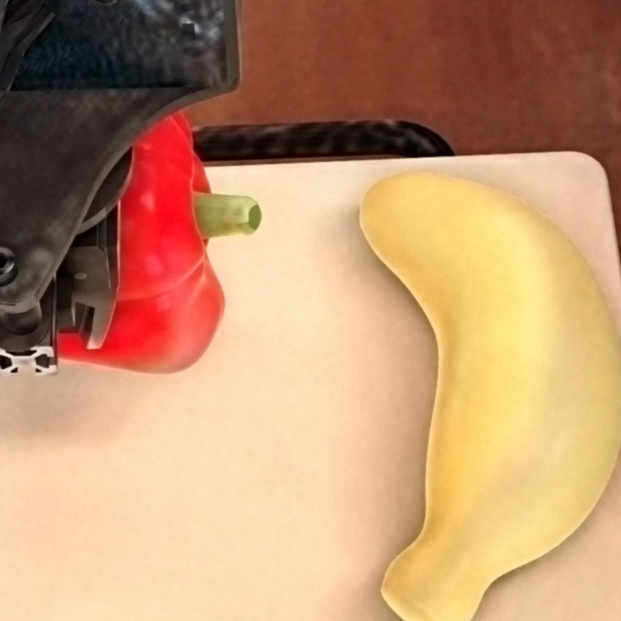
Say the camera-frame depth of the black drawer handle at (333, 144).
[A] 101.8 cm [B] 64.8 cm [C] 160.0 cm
[B]
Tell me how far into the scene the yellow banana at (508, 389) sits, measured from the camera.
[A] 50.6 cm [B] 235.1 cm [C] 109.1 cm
[A]
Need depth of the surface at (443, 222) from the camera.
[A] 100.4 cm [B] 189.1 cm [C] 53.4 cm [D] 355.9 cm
[C]
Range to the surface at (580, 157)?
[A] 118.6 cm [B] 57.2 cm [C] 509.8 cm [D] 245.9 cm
[B]
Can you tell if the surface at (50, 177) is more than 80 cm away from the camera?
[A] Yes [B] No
[B]
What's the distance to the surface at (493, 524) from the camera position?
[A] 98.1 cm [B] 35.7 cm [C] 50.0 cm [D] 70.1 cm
[C]
